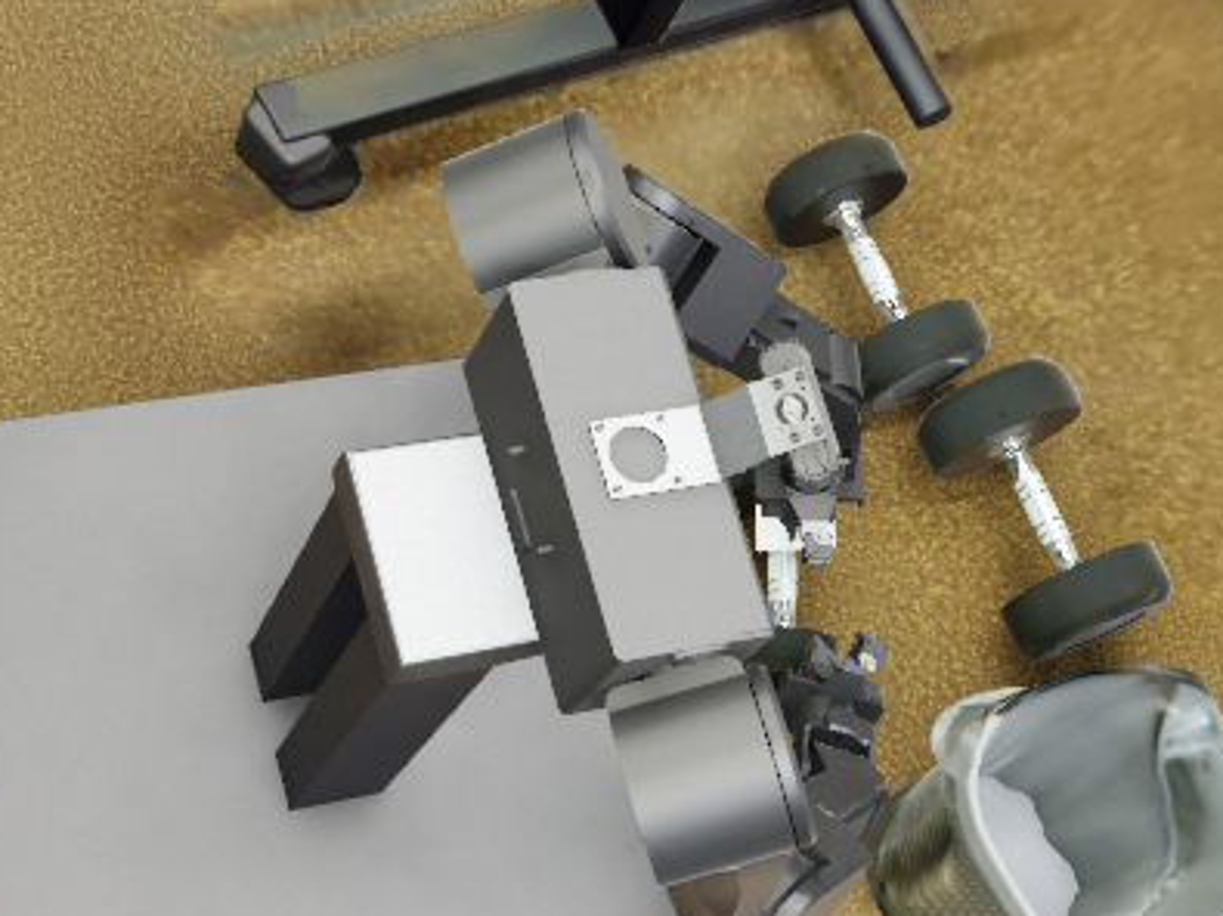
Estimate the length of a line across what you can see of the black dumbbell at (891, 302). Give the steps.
Real span ~ 28.2 cm
Endpoints: (813, 149), (935, 389)
Span in the image = sqrt((935 - 813)**2 + (389 - 149)**2) = 269 px
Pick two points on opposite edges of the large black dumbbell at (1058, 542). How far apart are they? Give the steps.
Real span ~ 29.5 cm
Endpoints: (976, 377), (1105, 637)
Span in the image = sqrt((1105 - 976)**2 + (637 - 377)**2) = 290 px
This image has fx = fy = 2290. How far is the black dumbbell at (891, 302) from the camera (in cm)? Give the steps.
Distance = focal length * real span / span in the image = 2290 * 28.2 / 269 = 240.1 cm
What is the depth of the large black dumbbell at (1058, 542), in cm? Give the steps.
Distance = focal length * real span / span in the image = 2290 * 29.5 / 290 = 232.9 cm
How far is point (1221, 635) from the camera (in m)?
2.456
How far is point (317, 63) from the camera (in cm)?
239.7
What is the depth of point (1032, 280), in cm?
254.4
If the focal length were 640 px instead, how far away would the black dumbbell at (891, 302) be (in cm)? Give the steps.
Distance = focal length * real span / span in the image = 640 * 28.2 / 269 = 67.1 cm
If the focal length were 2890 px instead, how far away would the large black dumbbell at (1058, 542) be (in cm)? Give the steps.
Distance = focal length * real span / span in the image = 2890 * 29.5 / 290 = 294.0 cm
